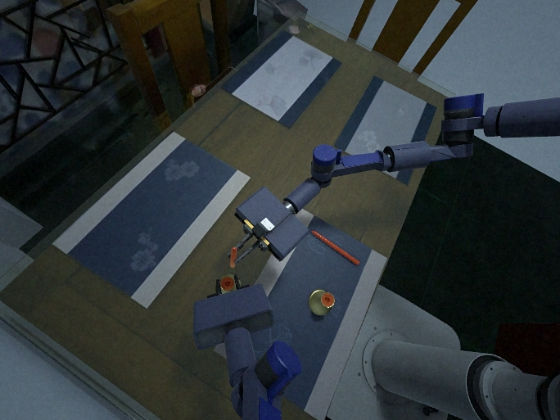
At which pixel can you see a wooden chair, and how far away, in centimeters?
(391, 45), 158.8 centimeters

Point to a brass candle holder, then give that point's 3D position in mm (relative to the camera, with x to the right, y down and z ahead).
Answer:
(316, 300), at (97, 239, 716)

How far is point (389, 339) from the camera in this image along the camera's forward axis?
1116mm

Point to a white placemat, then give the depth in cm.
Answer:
(267, 75), 103.8 cm

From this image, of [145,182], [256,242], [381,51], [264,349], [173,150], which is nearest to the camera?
[256,242]

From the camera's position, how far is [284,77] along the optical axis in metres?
1.048

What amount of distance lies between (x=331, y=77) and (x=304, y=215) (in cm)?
63.5

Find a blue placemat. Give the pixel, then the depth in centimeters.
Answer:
(117,241), 72.1 centimeters

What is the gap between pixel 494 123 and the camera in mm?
557

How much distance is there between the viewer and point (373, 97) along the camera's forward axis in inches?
42.17

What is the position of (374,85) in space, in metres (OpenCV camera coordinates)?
(0.395, -0.521, 1.101)

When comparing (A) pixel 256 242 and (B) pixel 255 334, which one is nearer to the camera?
(A) pixel 256 242

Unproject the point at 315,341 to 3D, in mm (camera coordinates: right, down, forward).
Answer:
(91, 336, 689)

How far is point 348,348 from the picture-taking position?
693mm

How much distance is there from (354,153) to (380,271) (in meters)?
0.415

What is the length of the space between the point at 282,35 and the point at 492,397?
1376mm

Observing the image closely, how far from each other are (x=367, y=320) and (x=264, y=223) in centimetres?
82.8

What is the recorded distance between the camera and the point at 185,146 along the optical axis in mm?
863

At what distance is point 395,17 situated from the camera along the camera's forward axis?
1.475 metres

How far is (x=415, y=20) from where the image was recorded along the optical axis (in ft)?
4.722

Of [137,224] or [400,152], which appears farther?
[137,224]
